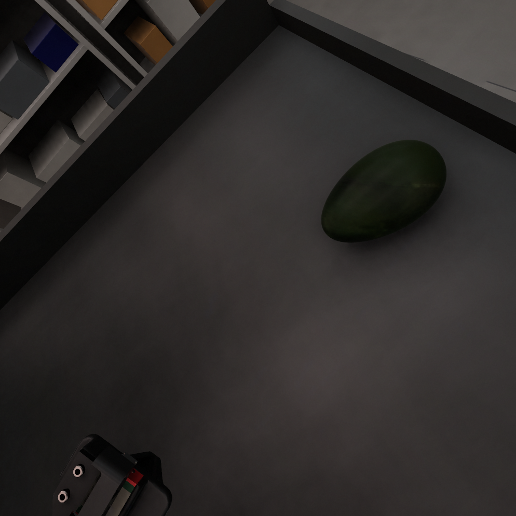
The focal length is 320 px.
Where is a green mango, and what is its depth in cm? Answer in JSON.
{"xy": [352, 211], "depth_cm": 23.7}
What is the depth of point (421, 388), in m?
0.225
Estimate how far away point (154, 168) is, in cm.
47.4
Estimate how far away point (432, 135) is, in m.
0.288
